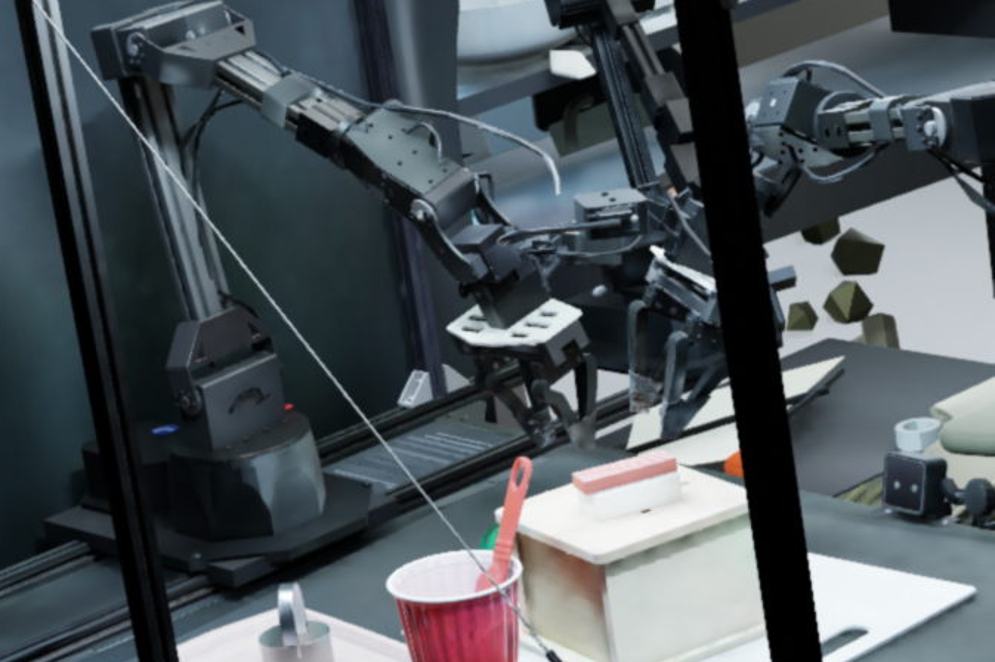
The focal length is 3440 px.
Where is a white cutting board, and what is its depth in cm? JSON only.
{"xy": [852, 608], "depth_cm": 261.0}
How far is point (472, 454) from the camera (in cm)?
305.7
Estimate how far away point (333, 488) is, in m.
2.979
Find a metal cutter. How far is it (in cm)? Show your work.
Location: (309, 646)
Edges: (258, 640), (329, 628)
Span in the image = sqrt((329 - 258)**2 + (640 - 628)**2) = 72 px
True span ~ 5.5 cm
Distance = focal length * true span / span in the image = 3440 * 5.5 / 72 = 262.8 cm
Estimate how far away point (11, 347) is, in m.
2.977
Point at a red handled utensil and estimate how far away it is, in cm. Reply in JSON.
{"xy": [497, 574], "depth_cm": 252.4}
